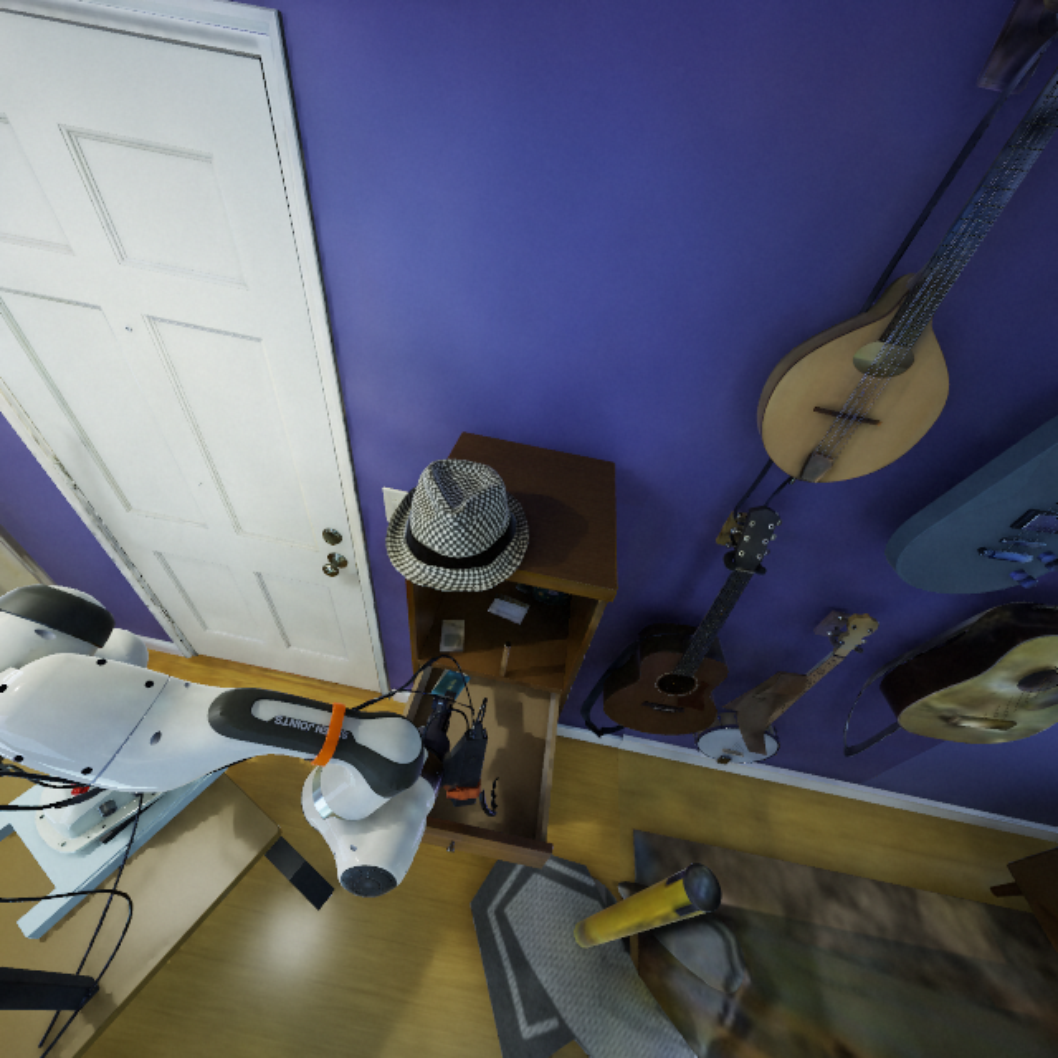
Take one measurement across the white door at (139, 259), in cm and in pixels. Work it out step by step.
Actual size ≈ 195.9 cm
Opposite edges: (95, 26), (214, 656)
Size in pixels = √((214 - 95)² + (656 - 26)²) = 641 px
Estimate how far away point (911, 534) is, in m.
0.846
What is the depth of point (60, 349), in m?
1.031
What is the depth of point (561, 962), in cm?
135.1
